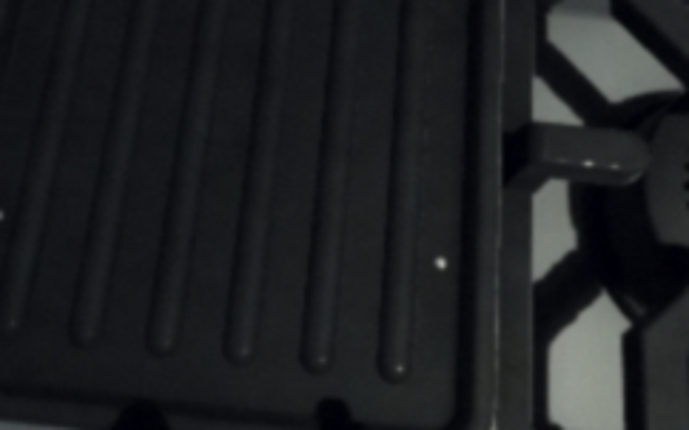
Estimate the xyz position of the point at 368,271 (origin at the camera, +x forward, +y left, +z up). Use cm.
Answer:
(15.8, -0.4, -1.0)

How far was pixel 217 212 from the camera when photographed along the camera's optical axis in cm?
15.8

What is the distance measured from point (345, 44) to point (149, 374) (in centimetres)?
7.4

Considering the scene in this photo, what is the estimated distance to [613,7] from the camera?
0.577 feet

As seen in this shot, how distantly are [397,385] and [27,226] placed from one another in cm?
7.3

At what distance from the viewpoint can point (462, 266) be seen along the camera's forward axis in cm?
15.9

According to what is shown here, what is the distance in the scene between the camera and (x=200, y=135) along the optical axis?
0.159m

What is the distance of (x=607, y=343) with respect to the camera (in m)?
0.195

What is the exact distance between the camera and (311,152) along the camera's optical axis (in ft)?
0.535

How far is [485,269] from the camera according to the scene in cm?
15.5

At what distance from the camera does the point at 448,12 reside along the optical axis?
174mm

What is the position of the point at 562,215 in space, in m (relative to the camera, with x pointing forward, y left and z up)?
(0.202, -0.051, 0.001)

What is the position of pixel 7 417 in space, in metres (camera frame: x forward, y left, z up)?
(0.140, 0.057, -0.034)

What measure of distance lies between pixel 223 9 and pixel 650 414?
10.8cm

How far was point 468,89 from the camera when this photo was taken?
16.8 centimetres
